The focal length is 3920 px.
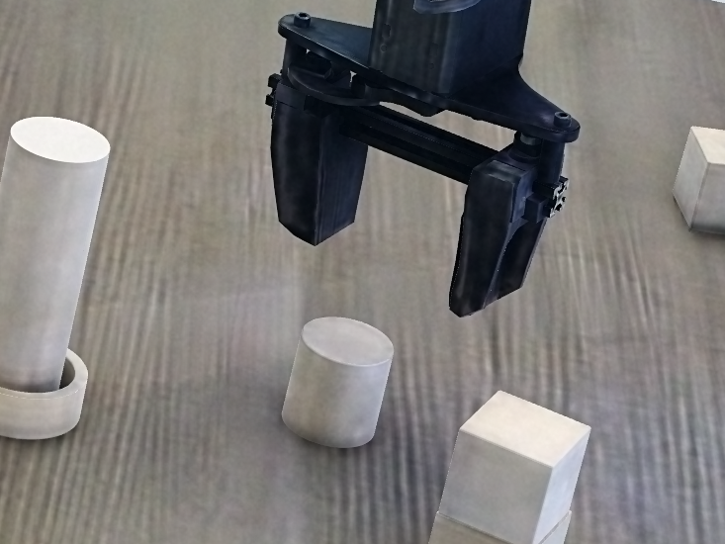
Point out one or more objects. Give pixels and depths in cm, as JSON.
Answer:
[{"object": "thick pale cylinder", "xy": [40, 249], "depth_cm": 112.1}, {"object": "short pale cylinder", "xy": [348, 359], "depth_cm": 116.8}]

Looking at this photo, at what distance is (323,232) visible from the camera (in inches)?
46.90

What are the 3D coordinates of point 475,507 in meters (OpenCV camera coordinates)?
(0.031, 0.066, 1.094)

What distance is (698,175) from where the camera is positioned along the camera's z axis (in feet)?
4.497

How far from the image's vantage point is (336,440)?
117.8cm

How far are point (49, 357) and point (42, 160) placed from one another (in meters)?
0.065

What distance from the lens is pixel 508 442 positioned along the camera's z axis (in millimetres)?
1086

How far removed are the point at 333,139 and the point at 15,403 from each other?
0.127 metres

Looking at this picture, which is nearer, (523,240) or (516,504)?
(516,504)

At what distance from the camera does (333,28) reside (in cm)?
118.0

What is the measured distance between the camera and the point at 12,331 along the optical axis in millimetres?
1133

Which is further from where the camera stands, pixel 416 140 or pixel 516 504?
pixel 416 140

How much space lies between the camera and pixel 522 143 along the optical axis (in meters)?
1.148

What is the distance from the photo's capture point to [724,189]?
4.488 ft

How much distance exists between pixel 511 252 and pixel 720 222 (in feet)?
0.695

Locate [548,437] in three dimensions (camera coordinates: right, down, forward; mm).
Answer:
(52, 46, 1093)

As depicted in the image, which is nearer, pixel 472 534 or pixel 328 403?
pixel 472 534

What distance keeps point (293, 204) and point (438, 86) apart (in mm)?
68
